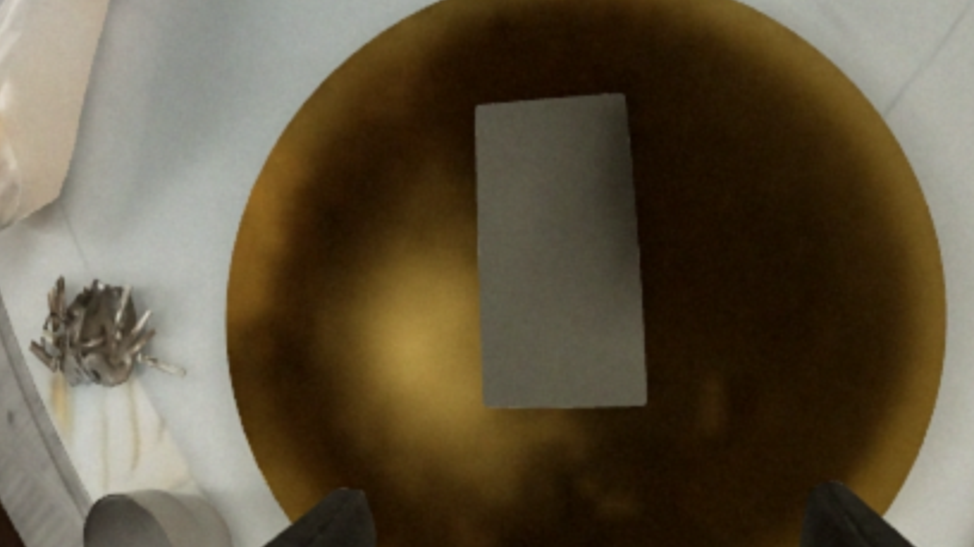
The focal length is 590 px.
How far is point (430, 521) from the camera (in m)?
0.203
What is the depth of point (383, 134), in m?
0.248
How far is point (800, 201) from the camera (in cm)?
22.6
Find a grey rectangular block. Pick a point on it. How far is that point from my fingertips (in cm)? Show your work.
Where the fingertips would meet: pixel (589, 520), depth ≈ 9.1 cm
Grey rectangular block: pixel (545, 287), depth ≈ 18.8 cm
Forward = object depth − fingertip depth = 18.8 − 9.1 = 9.7 cm
Right of the fingertips ≈ -0.4 cm
Down from the fingertips ≈ -2.9 cm
Distance = √(forward² + right² + down²) = √(9.7² + (-0.4)² + (-2.9)²) = 10.1 cm
